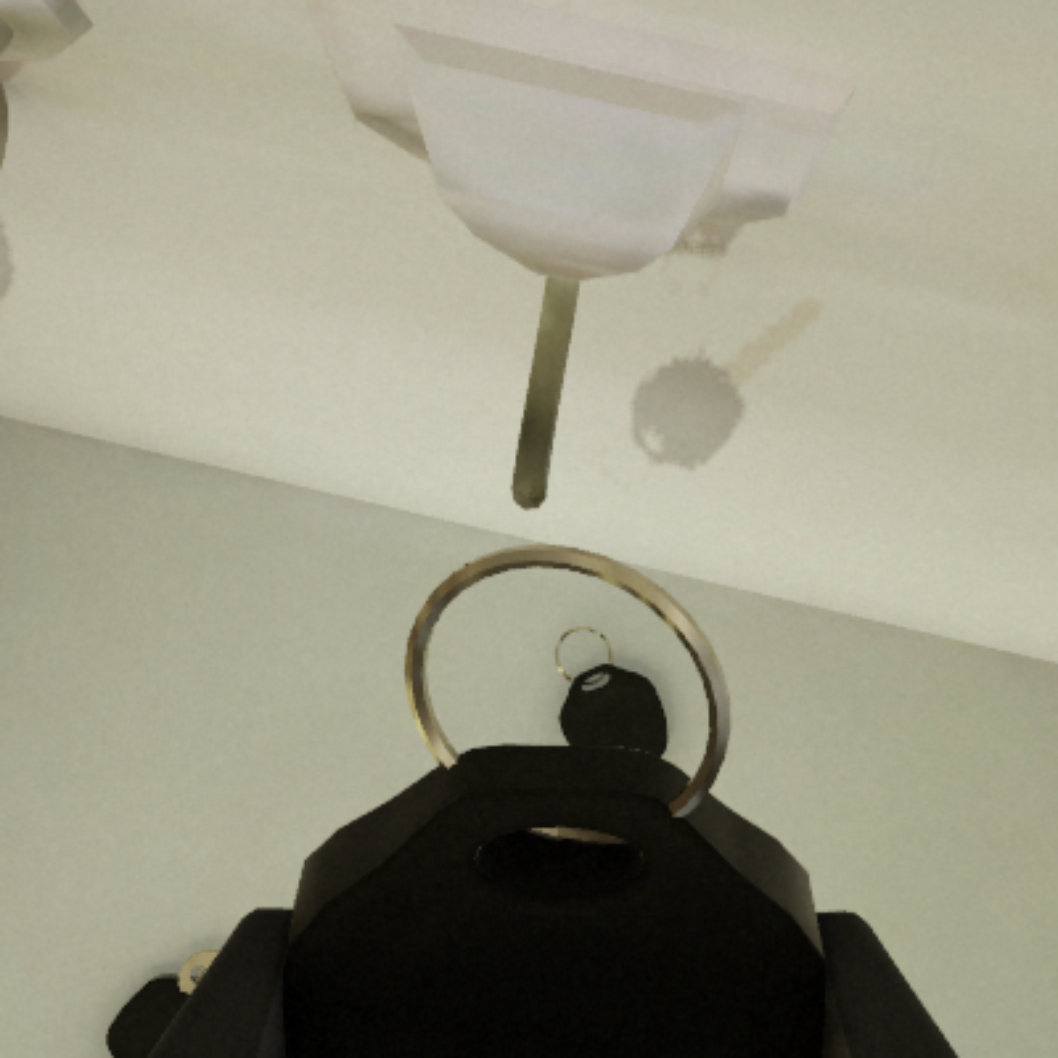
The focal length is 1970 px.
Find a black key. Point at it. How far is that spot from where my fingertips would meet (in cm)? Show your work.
Where the fingertips would meet: pixel (553, 972), depth ≈ 12.8 cm
Black key: pixel (625, 702), depth ≈ 63.8 cm
Forward = object depth - fingertip depth = 63.8 - 12.8 = 51.0 cm
Right of the fingertips ≈ 2.3 cm
Down from the fingertips ≈ 2.7 cm
Straight-line distance = √(forward² + right² + down²) = √(51.0² + 2.3² + 2.7²) = 51.1 cm
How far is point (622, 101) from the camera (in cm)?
8.5
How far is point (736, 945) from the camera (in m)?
0.116
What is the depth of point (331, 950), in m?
0.116
